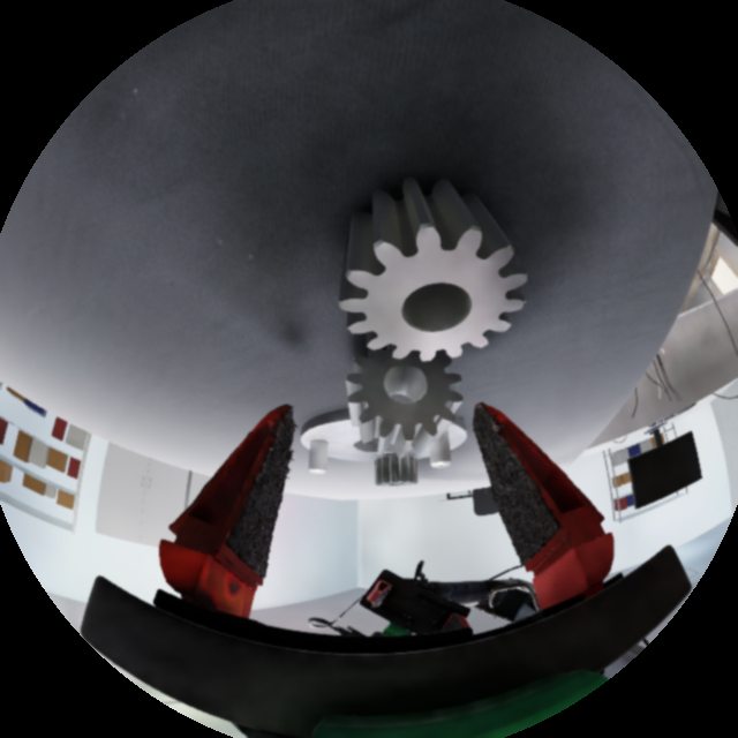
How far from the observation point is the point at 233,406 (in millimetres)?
171

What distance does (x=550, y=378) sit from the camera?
0.450ft

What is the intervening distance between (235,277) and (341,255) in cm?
3.6

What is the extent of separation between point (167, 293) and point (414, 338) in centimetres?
9.1

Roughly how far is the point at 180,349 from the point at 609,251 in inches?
7.33

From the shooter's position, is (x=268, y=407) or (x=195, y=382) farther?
(x=268, y=407)

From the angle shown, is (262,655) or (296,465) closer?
(262,655)

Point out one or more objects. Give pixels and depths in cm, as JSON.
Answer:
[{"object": "planetary gear", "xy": [403, 416], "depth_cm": 8.8}]

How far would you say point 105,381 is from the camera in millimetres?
144

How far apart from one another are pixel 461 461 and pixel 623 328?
28.5 cm

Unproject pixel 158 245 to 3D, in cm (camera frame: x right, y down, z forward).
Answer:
(-6.7, -4.0, 6.2)

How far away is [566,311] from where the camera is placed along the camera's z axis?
89 mm

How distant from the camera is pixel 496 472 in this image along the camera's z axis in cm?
7.8

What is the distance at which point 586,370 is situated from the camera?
12.9 centimetres

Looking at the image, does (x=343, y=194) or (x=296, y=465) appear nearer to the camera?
(x=343, y=194)

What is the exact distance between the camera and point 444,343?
0.067 metres

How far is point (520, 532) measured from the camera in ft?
0.192

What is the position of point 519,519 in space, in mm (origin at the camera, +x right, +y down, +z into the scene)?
(43, 43, 61)
